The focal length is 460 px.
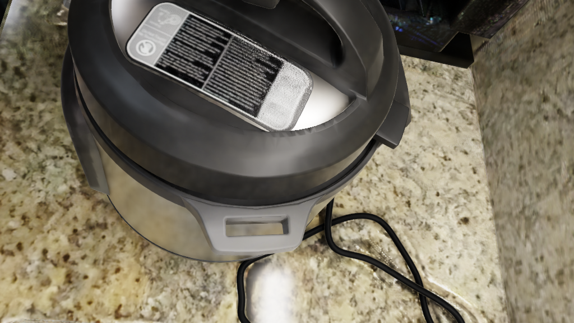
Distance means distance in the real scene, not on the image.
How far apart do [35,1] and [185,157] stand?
0.41m

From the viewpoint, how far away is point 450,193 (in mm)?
584

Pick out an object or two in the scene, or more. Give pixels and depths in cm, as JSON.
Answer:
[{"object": "black power cord", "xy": [328, 218], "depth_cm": 50.4}]

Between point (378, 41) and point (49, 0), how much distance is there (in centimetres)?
43.9

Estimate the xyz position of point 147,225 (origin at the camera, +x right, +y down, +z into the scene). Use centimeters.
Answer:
(-11.5, 5.2, 38.0)

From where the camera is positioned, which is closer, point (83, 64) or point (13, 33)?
point (83, 64)

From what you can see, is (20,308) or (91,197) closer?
(20,308)

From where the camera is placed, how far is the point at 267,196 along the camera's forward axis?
29.3 cm

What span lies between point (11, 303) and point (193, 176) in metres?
0.26

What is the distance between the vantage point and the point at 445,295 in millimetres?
524

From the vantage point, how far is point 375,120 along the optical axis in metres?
0.30

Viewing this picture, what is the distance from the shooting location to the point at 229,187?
0.28 meters

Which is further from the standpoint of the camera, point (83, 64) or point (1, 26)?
point (1, 26)

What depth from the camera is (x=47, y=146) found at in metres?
0.47

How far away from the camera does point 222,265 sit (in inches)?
18.57

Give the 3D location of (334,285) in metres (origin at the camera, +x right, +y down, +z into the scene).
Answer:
(0.051, 0.133, 0.494)

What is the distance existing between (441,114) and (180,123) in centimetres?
46.6

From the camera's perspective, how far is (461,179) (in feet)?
1.96
